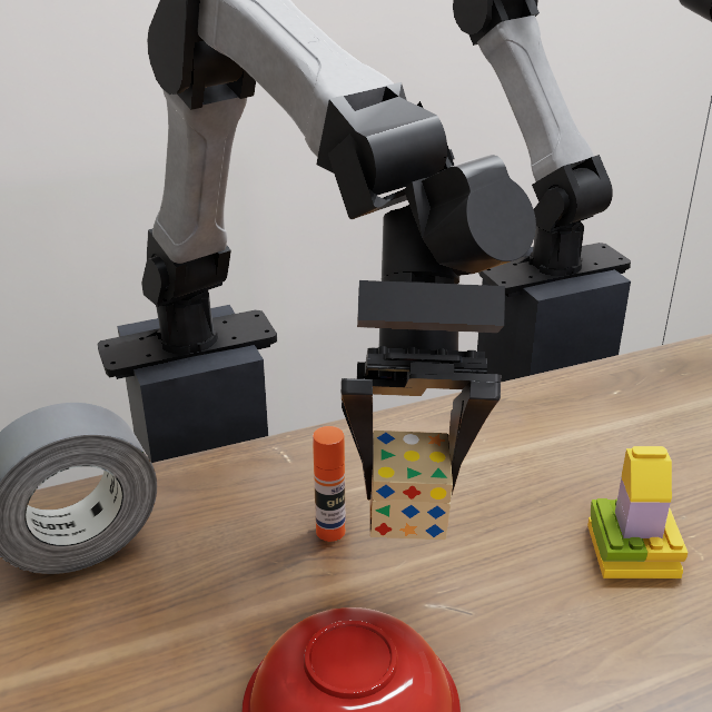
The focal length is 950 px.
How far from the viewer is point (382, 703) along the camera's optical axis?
620mm

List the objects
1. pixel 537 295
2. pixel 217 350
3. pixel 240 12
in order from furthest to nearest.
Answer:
pixel 537 295
pixel 217 350
pixel 240 12

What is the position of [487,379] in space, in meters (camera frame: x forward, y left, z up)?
(0.623, -0.087, -0.016)

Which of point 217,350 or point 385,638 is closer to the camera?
point 385,638

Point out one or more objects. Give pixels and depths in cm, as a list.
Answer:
- grey tape [65, 437]: 72.0 cm
- patterned cube [403, 456]: 68.4 cm
- orange glue stick [325, 484]: 78.3 cm

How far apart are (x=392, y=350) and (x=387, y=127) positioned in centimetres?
15.6

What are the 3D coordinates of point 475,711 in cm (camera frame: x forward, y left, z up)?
(67.1, -8.5, -25.2)

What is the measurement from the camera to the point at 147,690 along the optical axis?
687 mm

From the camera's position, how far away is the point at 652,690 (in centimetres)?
68.6

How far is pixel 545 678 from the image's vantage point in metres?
0.695

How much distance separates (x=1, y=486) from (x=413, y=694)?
340mm

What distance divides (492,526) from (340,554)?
13.7 cm

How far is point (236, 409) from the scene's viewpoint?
3.588 ft

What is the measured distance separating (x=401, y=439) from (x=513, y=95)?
2.141 feet

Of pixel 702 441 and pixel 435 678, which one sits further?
pixel 702 441

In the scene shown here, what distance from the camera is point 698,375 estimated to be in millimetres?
1039

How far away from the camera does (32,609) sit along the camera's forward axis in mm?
754

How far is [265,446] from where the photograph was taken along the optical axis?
0.933 metres
